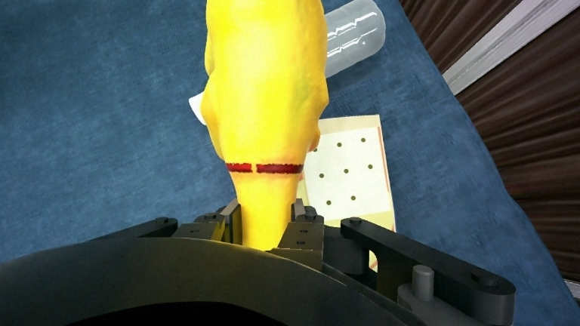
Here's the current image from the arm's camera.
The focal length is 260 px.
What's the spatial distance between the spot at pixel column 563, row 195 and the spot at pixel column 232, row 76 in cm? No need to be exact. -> Roughly 65 cm.
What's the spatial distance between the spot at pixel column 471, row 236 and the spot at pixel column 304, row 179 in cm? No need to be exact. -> Roughly 20 cm.
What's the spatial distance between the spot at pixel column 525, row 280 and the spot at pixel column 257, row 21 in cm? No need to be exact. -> Roughly 37 cm.
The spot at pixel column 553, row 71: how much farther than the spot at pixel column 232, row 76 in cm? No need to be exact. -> Close to 25 cm.
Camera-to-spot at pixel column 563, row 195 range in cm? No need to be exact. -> About 48 cm from the camera.
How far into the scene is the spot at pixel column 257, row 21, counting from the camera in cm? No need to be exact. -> The depth is 12 cm.
